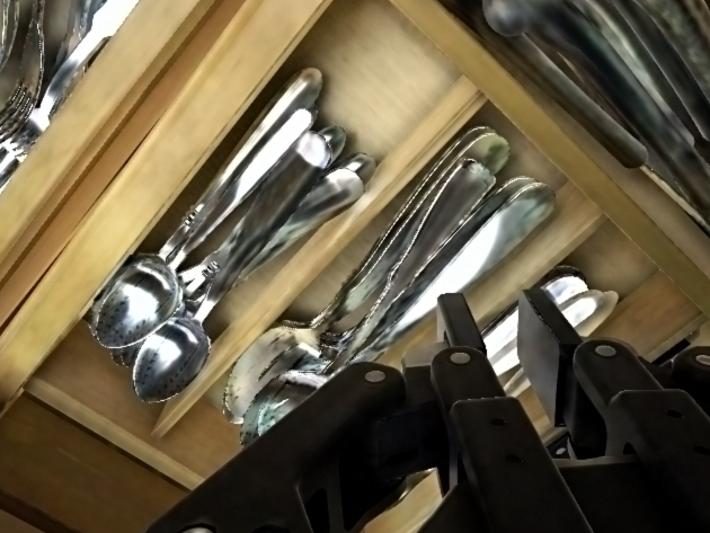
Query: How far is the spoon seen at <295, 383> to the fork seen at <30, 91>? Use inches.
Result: 6.7
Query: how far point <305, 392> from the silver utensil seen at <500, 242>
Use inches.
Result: 4.8
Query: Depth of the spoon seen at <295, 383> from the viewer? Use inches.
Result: 11.5
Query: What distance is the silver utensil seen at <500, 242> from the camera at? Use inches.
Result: 10.0
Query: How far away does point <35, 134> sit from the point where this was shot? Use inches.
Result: 10.0
